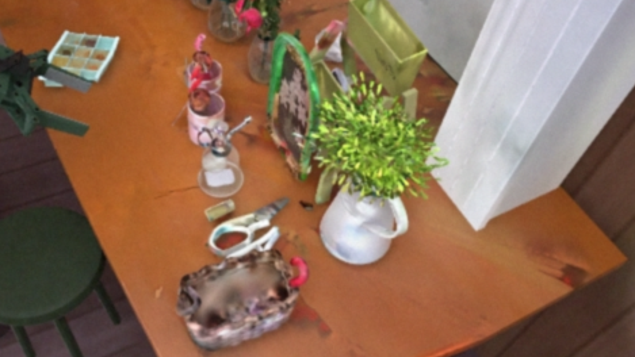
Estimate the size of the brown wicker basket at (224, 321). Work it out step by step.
True size ≈ 17.8 cm
Edge pixels: (184, 319), (308, 273)
Size in the image = sqrt((308 - 184)^2 + (319 - 273)^2) = 132 px
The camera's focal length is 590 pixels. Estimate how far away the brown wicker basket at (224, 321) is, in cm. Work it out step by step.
Depth = focal length * true size / size in the image = 590 * 17.8 / 132 = 79.6 cm
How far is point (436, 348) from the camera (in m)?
0.89
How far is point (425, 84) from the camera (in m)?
1.27
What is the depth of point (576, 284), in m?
1.00
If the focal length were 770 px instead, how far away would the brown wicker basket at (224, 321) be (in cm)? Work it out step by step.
Depth = focal length * true size / size in the image = 770 * 17.8 / 132 = 103.8 cm
